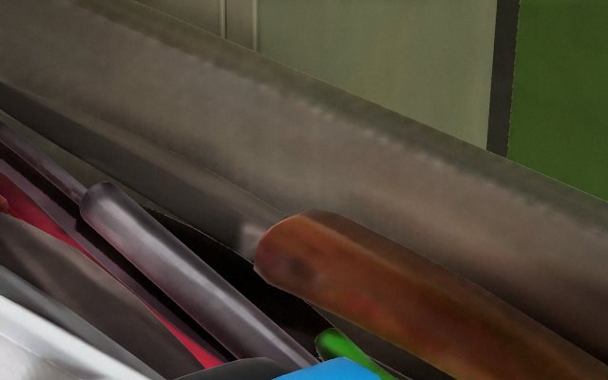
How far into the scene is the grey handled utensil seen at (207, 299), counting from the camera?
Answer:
49.6 centimeters or so.
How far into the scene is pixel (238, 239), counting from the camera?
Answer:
51.1 centimeters or so.
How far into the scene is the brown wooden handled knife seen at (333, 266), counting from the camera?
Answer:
48.6 centimeters or so.
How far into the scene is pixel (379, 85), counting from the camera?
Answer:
64.0 centimeters or so.
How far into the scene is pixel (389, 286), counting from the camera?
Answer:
48.0 centimeters or so.
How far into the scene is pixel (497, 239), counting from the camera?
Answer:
49.5 centimeters or so.
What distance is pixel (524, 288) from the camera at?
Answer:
Estimated at 49.5 centimeters.
